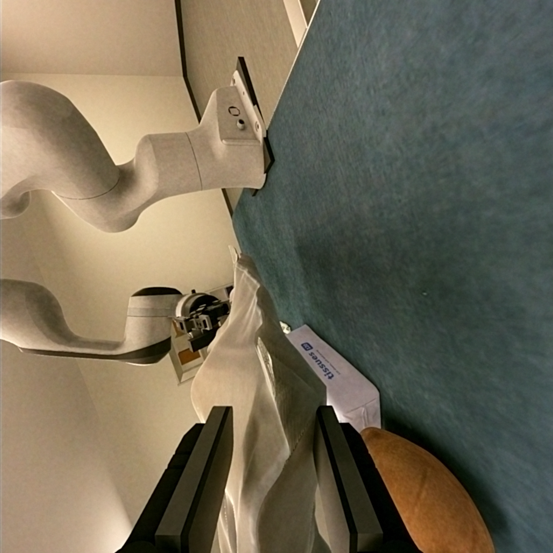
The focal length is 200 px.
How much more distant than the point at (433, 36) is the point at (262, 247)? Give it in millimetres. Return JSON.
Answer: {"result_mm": 500}
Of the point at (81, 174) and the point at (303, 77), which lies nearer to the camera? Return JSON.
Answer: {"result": "point at (303, 77)"}
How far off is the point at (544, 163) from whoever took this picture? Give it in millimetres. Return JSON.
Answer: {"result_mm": 119}
